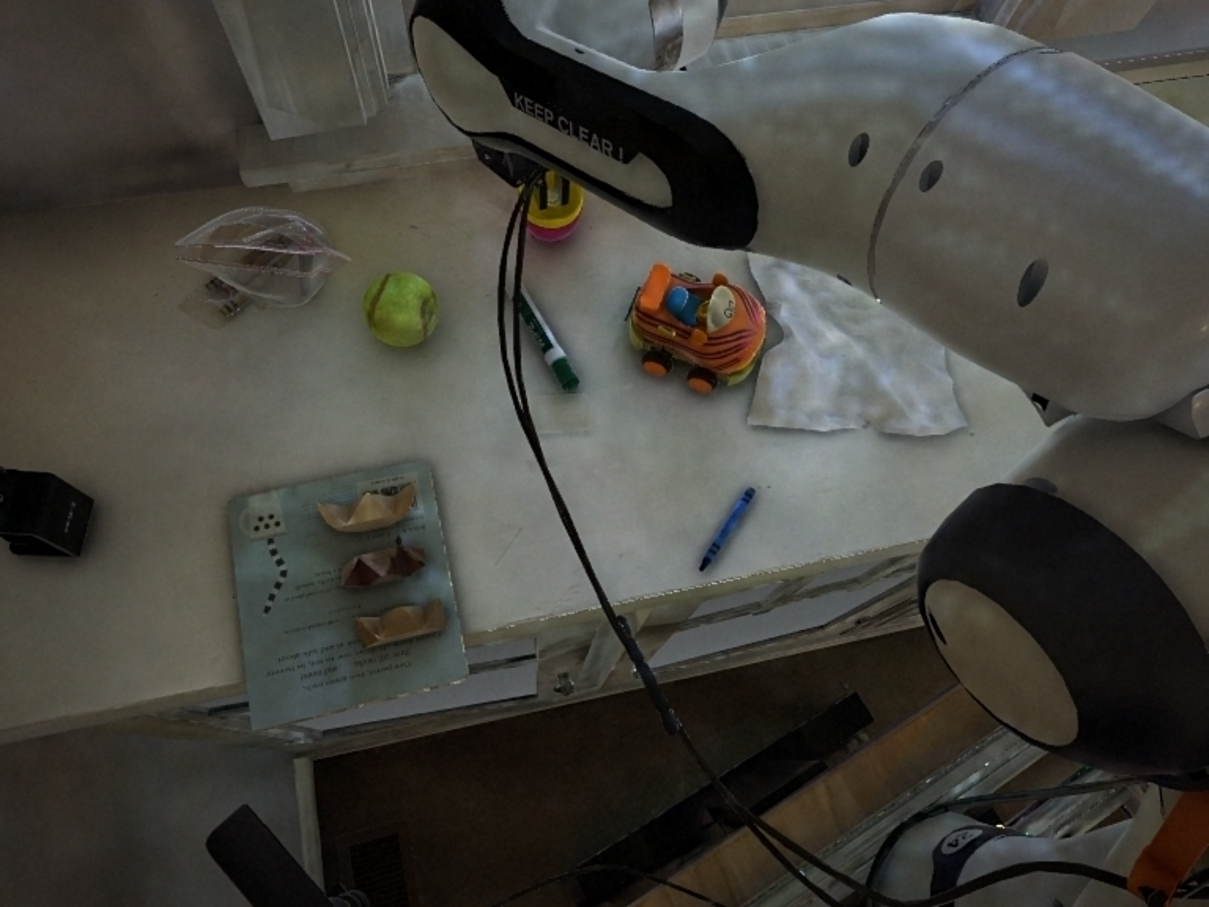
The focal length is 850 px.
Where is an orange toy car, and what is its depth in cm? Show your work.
Position in the image: (691, 333)
Edge pixels: (631, 303), (761, 351)
Apparent span = √((761 - 631)² + (351 - 303)²) = 139 px
Physical span ≈ 12.2 cm
Depth = focal length · physical span / apparent span = 850 · 12.2 / 139 = 74.6 cm
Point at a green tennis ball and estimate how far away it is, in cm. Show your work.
Position in the image: (414, 304)
Edge pixels: (373, 281), (428, 336)
Apparent span = √((428 - 373)² + (336 - 281)²) = 78 px
Physical span ≈ 6.3 cm
Depth = focal length · physical span / apparent span = 850 · 6.3 / 78 = 68.7 cm
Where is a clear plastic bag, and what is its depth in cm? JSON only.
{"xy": [255, 270], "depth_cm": 66.6}
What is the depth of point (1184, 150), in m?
0.260
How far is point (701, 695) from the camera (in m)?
1.717
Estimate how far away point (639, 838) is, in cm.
151.4
